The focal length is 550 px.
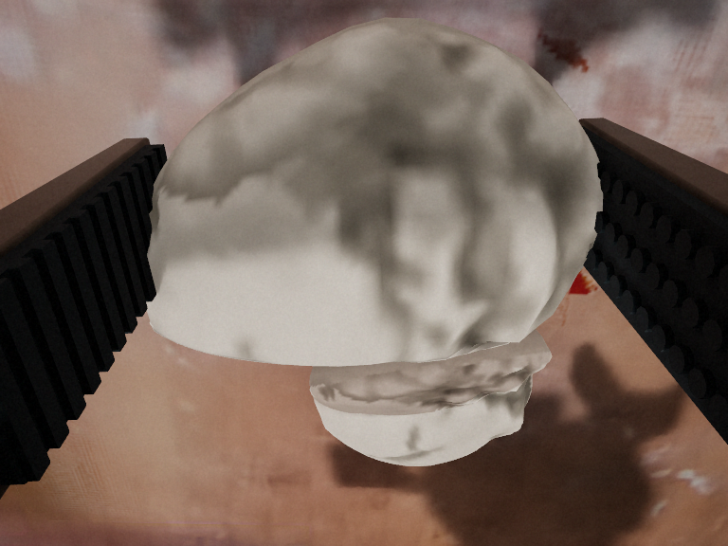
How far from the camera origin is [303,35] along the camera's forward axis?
13.6 centimetres

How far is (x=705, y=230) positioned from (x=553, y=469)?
215mm

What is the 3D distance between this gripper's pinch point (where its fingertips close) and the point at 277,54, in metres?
0.056

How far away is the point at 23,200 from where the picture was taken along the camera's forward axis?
65 mm

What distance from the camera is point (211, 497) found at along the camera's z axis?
0.249 metres

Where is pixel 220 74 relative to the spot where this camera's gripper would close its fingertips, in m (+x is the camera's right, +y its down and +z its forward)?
(-0.037, -0.033, 0.038)

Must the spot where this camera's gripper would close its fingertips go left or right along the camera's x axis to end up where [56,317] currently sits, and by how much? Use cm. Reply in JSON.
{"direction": "left", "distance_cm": 3.3}

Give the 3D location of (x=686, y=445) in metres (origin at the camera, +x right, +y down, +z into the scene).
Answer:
(0.139, 0.074, 0.236)

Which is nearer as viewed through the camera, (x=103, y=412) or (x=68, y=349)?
(x=68, y=349)

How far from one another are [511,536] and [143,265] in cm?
26.0

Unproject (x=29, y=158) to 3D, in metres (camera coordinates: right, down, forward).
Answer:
(-0.093, -0.032, 0.153)

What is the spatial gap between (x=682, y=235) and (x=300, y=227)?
4.5cm

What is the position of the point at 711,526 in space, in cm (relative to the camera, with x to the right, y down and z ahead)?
(17.5, 12.8, 27.5)

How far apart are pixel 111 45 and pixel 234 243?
93mm

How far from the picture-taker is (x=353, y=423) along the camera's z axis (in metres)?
0.170

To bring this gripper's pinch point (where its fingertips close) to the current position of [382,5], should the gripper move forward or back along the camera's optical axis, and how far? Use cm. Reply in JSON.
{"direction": "forward", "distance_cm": 3.0}

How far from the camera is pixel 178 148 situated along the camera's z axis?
3.14 inches

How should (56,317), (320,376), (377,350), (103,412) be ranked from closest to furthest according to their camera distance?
(56,317)
(377,350)
(320,376)
(103,412)

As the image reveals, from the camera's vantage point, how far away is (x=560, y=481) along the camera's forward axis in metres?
0.249

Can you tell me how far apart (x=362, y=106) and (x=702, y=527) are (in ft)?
1.007

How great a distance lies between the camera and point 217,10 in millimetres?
132

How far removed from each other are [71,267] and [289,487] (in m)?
0.210

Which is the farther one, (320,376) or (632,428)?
(632,428)

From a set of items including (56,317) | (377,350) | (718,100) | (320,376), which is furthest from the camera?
(320,376)

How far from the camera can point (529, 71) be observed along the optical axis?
7.4 cm

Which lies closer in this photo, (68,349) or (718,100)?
(68,349)

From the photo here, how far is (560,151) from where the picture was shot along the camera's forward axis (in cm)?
7.4
